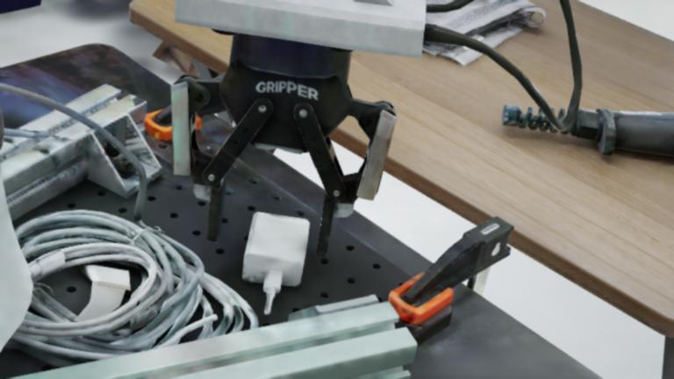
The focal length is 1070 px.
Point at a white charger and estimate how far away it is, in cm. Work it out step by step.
Position in the image: (263, 259)
Edges: (244, 259), (302, 269)
Apparent size = sqrt((302 - 244)**2 + (269 - 259)**2) = 59 px
Actual size ~ 3.8 cm
Depth = focal length * actual size / apparent size = 1070 * 3.8 / 59 = 68.9 cm
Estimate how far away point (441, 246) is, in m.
2.010
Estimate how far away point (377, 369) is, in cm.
60.7
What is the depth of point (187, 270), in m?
0.674
